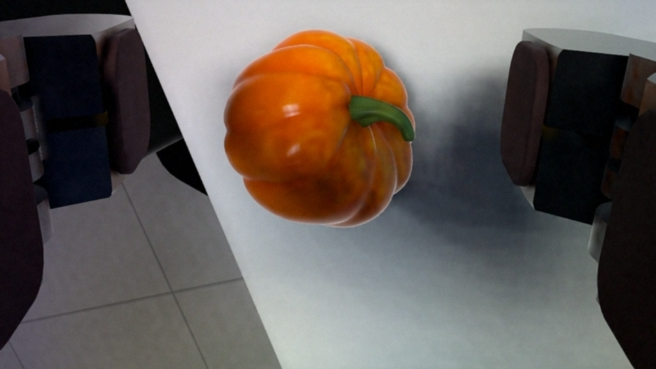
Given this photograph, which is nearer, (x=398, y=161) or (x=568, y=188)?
(x=568, y=188)

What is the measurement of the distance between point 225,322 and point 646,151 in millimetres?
1326

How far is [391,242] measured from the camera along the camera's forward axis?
0.295 m

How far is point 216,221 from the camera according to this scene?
48.53 inches

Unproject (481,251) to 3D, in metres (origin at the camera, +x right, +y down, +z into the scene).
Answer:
(0.076, 0.033, 0.282)

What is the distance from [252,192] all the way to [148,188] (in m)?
1.088

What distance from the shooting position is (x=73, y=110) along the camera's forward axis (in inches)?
4.26

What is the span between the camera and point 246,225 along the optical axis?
31.8 centimetres

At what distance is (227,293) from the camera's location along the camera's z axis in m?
1.291

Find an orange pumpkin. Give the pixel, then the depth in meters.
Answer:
[304, 113], 0.201 meters

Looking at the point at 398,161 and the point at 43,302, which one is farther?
the point at 43,302

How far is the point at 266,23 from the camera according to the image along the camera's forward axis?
274 mm

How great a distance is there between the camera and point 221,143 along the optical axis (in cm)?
30.4

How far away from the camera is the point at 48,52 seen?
0.103m

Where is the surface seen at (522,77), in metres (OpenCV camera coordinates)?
(0.043, -0.023, 0.125)

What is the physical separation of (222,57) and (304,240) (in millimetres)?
105

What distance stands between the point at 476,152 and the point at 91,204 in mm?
1224

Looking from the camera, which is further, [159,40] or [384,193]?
[159,40]
